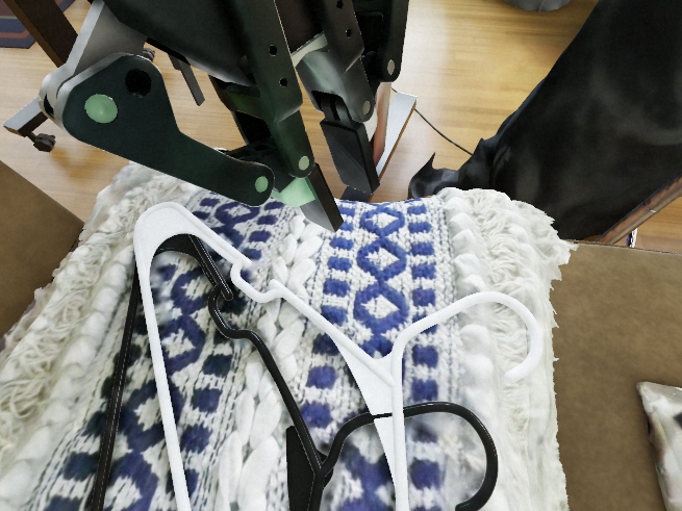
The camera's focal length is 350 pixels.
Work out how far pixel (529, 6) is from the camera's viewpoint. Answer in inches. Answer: 57
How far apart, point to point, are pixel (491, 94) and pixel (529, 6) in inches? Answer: 24
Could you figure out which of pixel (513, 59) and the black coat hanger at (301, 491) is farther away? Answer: pixel (513, 59)
